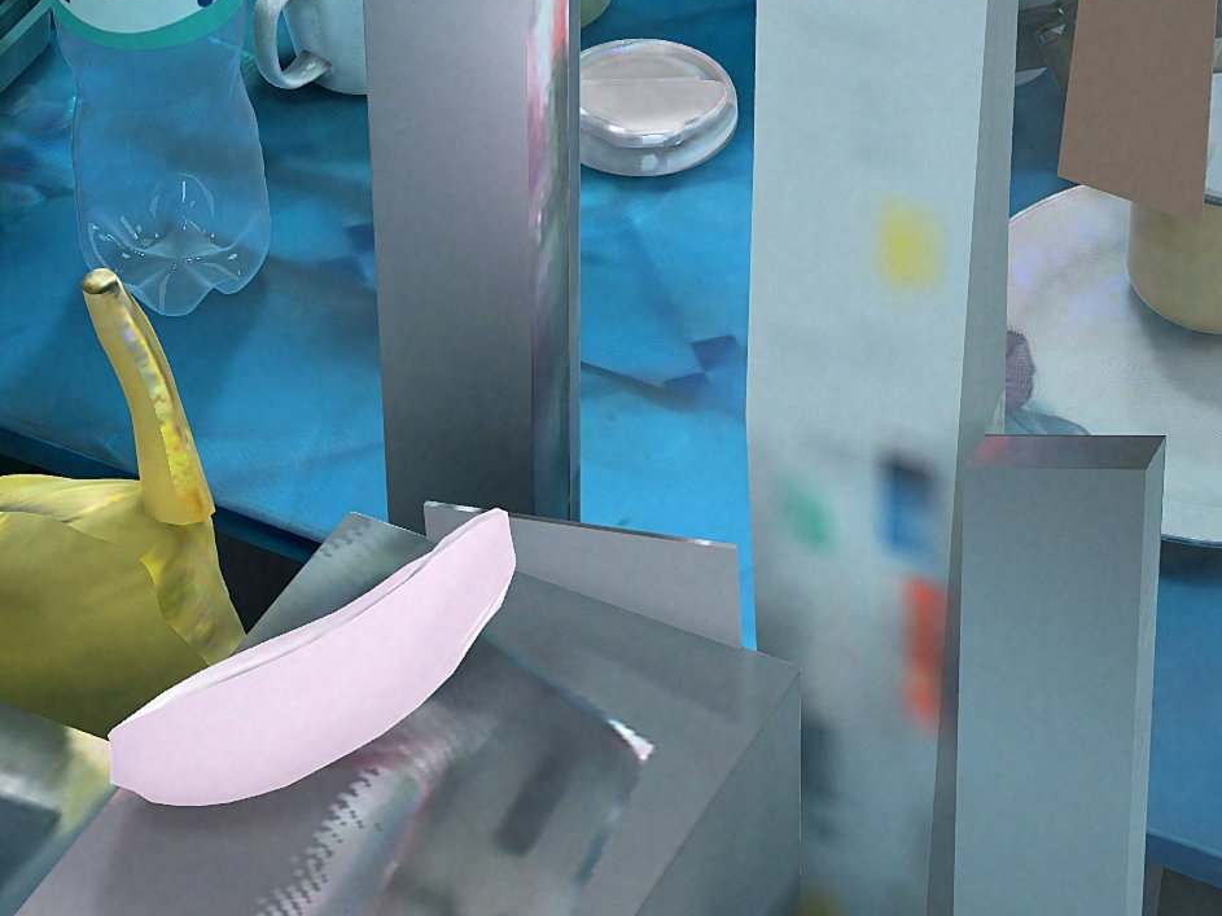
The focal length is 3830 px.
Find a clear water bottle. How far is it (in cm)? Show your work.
Position in the image: (192, 210)
Edge pixels: (75, 100), (243, 84)
Apparent span = √((243 - 75)² + (100 - 84)²) = 169 px
True span ≈ 6.7 cm
Depth = focal length · true span / apparent span = 3830 · 6.7 / 169 = 151.8 cm
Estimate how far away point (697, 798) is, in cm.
108.2
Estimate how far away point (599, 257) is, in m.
1.635
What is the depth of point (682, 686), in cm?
111.4
